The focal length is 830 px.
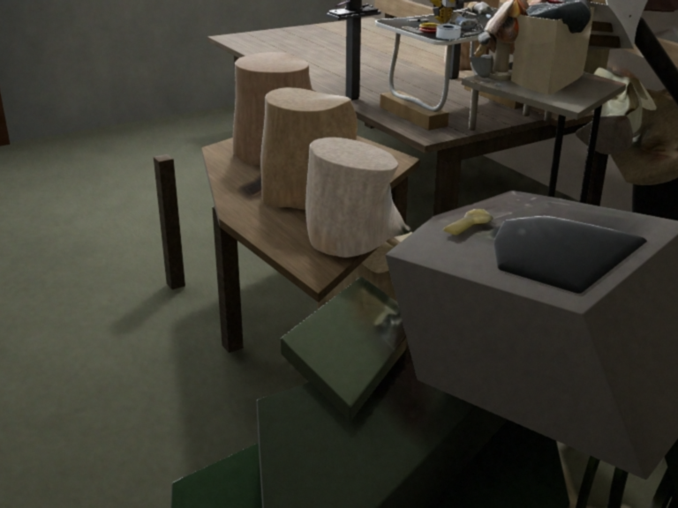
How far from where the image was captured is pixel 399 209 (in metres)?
3.065

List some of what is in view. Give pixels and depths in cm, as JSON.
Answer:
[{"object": "beige carton", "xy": [535, 68], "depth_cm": 279.3}]

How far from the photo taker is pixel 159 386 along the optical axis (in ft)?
8.983

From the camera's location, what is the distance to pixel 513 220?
6.506 feet

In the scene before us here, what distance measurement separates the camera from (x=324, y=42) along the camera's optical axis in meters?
4.259

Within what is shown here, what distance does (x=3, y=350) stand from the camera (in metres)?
2.920

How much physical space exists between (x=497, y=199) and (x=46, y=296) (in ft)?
6.221

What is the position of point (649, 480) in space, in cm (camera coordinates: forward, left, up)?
(234.6, -89.4, -65.3)

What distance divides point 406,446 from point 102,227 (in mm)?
2479

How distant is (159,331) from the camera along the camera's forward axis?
303.0 cm

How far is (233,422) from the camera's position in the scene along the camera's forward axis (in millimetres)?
2579

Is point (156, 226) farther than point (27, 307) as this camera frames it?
Yes

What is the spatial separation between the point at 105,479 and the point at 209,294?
3.386 ft

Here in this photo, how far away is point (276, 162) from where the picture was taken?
257.6cm

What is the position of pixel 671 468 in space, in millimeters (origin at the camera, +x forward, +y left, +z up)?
(1675, -685, -443)

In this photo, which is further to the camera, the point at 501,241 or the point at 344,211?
the point at 344,211

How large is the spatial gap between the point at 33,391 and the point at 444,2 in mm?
1966

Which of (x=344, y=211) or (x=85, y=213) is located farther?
(x=85, y=213)
